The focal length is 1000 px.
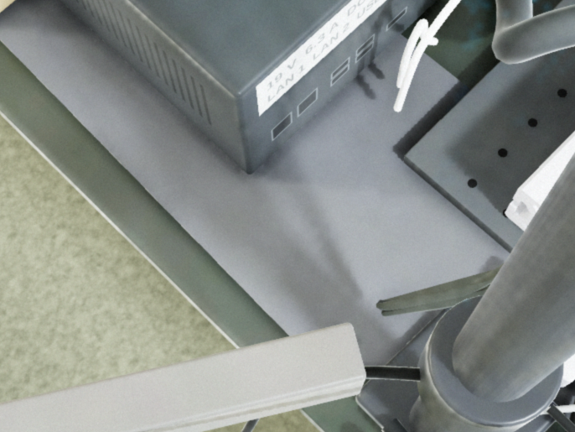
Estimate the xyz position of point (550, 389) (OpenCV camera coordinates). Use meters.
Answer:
(0.092, 0.061, 0.353)

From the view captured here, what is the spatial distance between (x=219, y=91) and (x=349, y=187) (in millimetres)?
112

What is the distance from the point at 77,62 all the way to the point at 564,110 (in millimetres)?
284

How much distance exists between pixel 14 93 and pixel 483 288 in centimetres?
31.6

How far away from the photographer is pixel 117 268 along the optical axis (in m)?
1.320

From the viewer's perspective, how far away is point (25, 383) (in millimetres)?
1271

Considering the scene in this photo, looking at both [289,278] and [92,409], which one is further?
[289,278]

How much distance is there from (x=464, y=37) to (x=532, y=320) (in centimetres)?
37.2

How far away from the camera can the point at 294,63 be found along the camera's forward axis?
496 millimetres

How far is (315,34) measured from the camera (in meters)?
0.491

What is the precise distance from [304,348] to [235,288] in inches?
7.53

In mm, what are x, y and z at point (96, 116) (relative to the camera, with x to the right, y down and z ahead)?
(-112, -59, 583)

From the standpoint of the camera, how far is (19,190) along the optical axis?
4.461ft

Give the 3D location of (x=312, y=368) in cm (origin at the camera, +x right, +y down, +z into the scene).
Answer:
(0.9, 5.5, 36.0)

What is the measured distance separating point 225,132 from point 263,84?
5.8 cm

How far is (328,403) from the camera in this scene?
0.528 metres

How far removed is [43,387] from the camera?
4.164 ft

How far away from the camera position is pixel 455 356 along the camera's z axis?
349 millimetres

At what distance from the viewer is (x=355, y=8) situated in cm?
50.8
